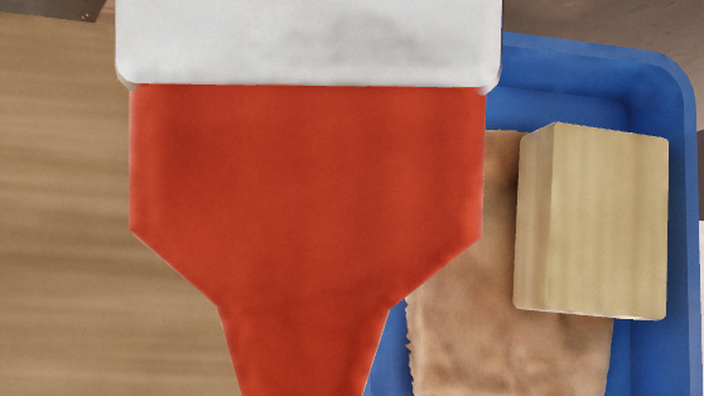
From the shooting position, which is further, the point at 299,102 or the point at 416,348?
the point at 416,348

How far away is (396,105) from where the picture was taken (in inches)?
3.09

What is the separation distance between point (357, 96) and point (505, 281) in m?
0.250

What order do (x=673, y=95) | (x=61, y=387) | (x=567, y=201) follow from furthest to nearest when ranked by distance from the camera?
1. (x=673, y=95)
2. (x=567, y=201)
3. (x=61, y=387)

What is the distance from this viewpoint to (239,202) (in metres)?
0.077

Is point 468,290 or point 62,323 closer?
point 62,323

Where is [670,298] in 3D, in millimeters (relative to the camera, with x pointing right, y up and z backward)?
(156, -50, -316)

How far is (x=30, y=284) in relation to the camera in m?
0.263

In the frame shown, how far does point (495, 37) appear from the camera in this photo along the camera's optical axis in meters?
0.079

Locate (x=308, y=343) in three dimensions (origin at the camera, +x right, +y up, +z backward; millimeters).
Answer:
(-6, -19, -79)

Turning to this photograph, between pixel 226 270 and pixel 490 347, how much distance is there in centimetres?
25.2

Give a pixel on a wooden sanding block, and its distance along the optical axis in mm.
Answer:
(611, 213), 296 mm

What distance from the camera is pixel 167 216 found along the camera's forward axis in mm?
77

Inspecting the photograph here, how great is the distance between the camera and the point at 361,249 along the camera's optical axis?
0.078 m

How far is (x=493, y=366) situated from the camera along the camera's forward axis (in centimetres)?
30.3

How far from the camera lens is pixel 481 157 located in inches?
3.20
